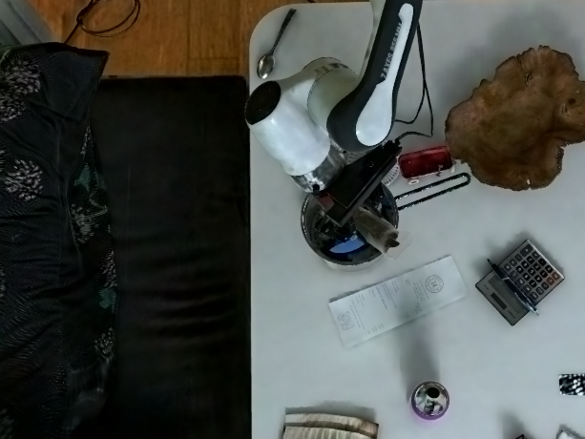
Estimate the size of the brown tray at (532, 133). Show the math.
True span ≈ 29.3 cm
Edges: (471, 173), (578, 73)
Apparent span = √((578 − 471)² + (173 − 73)²) = 146 px
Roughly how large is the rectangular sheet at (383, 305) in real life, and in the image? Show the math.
True span ≈ 24.5 cm
Edges: (337, 326), (459, 272)
Apparent span = √((459 − 337)² + (326 − 272)²) = 133 px
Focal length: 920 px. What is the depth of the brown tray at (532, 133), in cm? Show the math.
Distance from the camera = focal length × true span / apparent span = 920 × 29.3 / 146 = 184.6 cm
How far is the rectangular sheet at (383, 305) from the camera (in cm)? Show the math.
Distance from the camera = focal length × true span / apparent span = 920 × 24.5 / 133 = 169.5 cm
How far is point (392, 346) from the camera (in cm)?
166.0
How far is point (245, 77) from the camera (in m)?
2.02
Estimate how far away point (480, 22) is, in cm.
185.1
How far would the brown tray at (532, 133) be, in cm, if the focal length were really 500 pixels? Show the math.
Distance from the camera = focal length × true span / apparent span = 500 × 29.3 / 146 = 100.3 cm
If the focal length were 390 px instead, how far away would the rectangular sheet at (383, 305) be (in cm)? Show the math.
Distance from the camera = focal length × true span / apparent span = 390 × 24.5 / 133 = 71.8 cm
